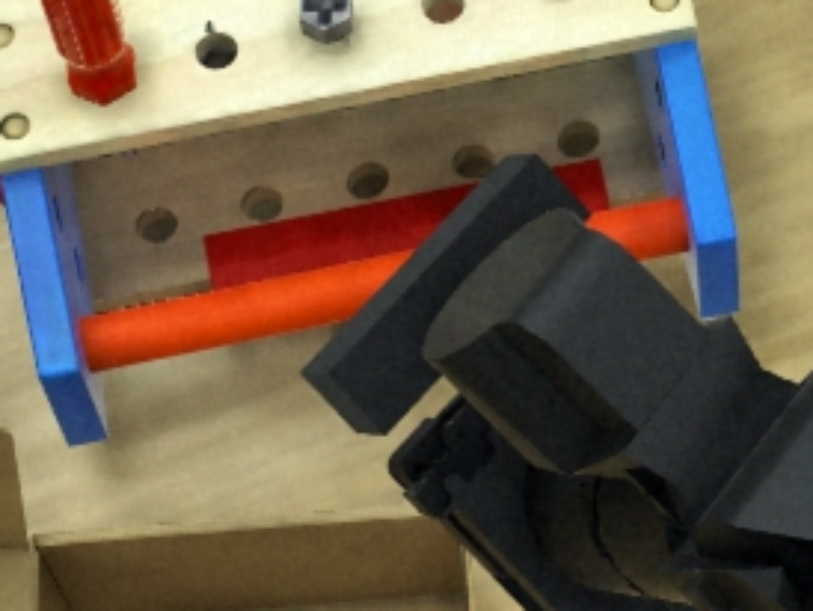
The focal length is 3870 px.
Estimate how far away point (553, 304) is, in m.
1.025
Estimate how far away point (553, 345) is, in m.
1.022
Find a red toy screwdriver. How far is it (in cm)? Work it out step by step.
Position in the image: (87, 51)
Edges: (49, 26), (118, 3)
Span in the image = √((118 − 49)² + (26 − 3)²) = 73 px
Physical span ≈ 2.5 cm
Distance from the camera = focal length × physical span ÷ span in the image = 3870 × 2.5 ÷ 73 = 132.5 cm
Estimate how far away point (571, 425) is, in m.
1.049
